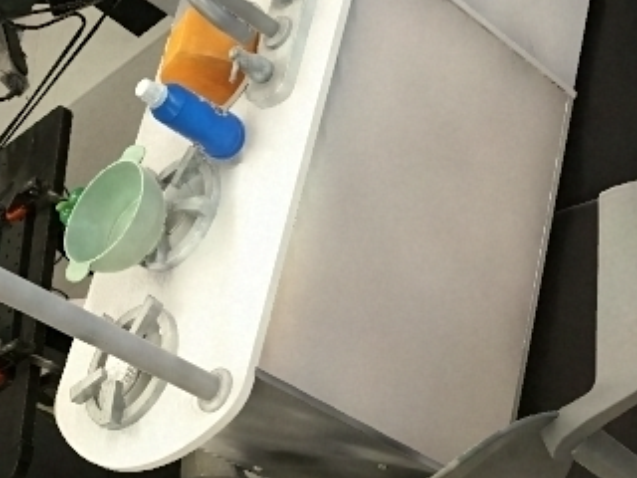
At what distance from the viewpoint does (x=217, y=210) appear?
4.928 feet

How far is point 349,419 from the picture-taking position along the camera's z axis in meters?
1.44

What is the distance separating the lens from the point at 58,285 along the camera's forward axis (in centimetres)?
353.0

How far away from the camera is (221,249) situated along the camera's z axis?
146.7 cm

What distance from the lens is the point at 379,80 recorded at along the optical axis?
1.54m

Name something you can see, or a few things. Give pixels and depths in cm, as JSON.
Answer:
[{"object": "blue bottle", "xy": [217, 138], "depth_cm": 148.7}, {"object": "light green bowl", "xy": [136, 222], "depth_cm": 145.5}]

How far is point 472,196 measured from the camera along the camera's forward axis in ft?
5.31

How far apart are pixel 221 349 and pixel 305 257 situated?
4.78 inches

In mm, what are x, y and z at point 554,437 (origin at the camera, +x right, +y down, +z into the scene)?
(214, 180, 1361)

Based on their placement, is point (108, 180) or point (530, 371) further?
point (530, 371)

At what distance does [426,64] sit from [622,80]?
311 mm

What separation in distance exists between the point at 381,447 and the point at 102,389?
28.3 centimetres

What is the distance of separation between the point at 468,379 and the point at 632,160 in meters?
0.36

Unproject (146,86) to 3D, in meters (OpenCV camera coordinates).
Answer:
(-0.169, -0.149, 1.452)

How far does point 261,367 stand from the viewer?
1377mm

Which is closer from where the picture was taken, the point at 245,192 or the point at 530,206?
the point at 245,192

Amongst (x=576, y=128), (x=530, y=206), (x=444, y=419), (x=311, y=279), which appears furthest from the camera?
(x=576, y=128)

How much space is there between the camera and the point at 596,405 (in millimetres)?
1347
